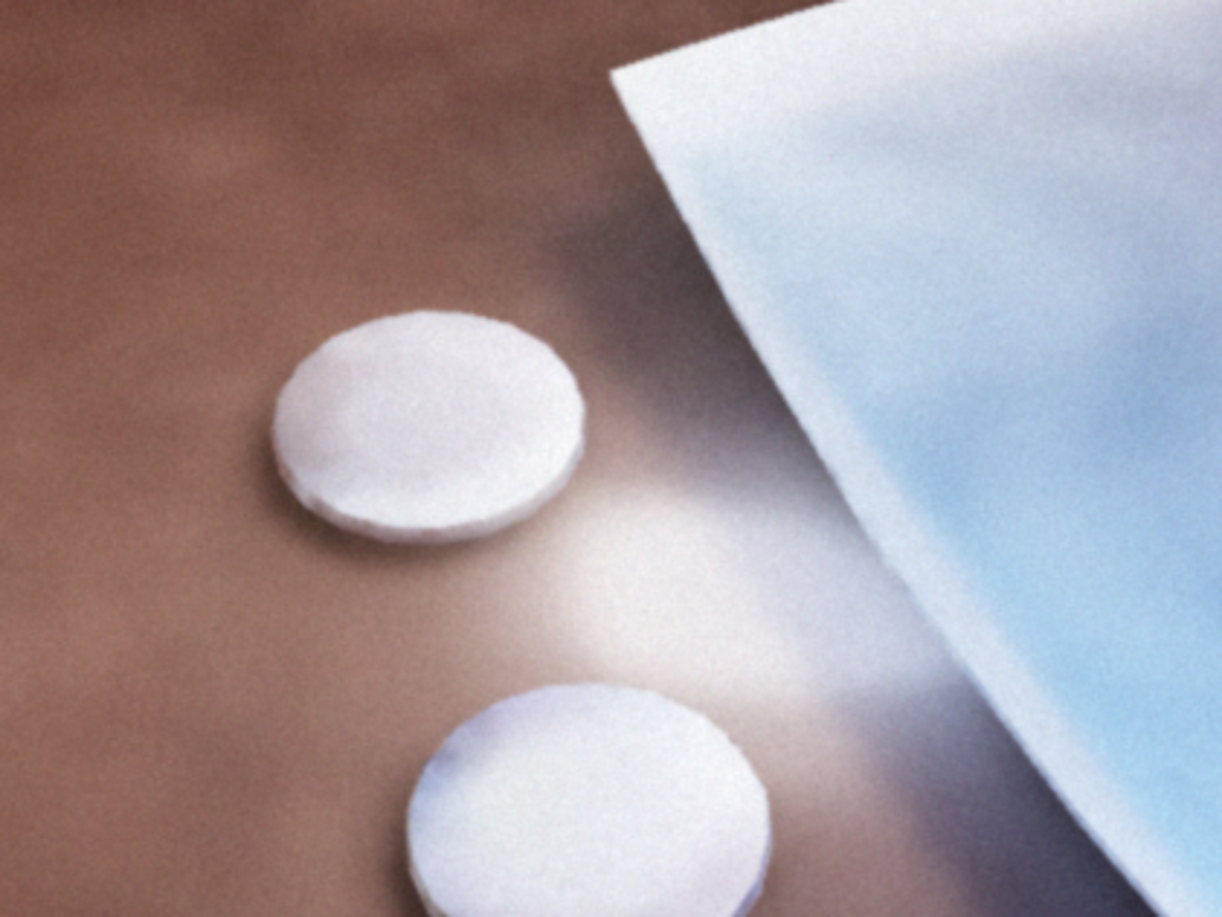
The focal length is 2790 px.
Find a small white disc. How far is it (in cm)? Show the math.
Pixel: (532, 784)
Edge pixels: (406, 835), (771, 835)
Span in the image = 771 − 406 = 365 px
Actual span ≈ 2.5 cm
Distance = focal length × actual span ÷ span in the image = 2790 × 2.5 ÷ 365 = 19.1 cm
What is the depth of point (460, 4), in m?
0.266
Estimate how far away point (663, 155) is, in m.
0.227
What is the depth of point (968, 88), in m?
0.231
